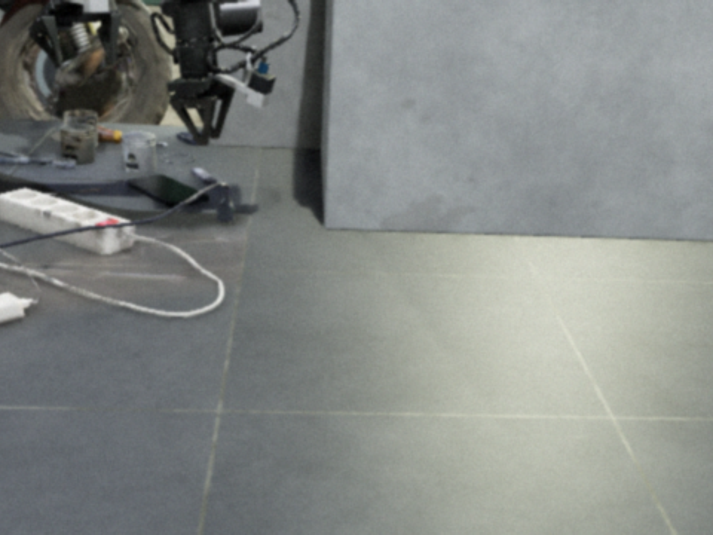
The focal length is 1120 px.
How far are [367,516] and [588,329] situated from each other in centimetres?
51.4

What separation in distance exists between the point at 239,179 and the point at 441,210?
16.28 inches

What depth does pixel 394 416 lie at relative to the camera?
1.141 m

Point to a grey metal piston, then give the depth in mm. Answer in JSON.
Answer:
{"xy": [138, 143], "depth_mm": 1909}

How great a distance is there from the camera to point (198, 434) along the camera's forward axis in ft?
3.577

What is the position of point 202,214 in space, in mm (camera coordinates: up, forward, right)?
(81, 1735, -237)

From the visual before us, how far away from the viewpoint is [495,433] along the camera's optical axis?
3.666 feet

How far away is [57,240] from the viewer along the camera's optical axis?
1596mm

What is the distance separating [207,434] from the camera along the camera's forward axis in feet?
3.580

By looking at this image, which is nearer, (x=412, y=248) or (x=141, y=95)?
(x=412, y=248)

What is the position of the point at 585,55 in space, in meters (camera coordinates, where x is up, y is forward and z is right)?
(0.307, 1.613, 0.333)

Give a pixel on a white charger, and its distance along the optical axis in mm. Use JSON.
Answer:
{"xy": [3, 302], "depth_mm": 1313}

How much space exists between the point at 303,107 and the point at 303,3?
19.2cm

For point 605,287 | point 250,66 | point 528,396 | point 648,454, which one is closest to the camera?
point 648,454

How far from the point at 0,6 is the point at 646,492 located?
1072 millimetres

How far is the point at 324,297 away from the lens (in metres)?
1.436

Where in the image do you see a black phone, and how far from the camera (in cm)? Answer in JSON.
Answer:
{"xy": [165, 190], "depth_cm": 180.4}

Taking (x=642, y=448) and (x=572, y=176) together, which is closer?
(x=642, y=448)

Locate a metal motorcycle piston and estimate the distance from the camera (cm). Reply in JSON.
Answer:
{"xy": [76, 138], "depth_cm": 194.5}

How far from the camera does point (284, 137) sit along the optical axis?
6.982ft

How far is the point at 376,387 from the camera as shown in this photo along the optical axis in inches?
47.36
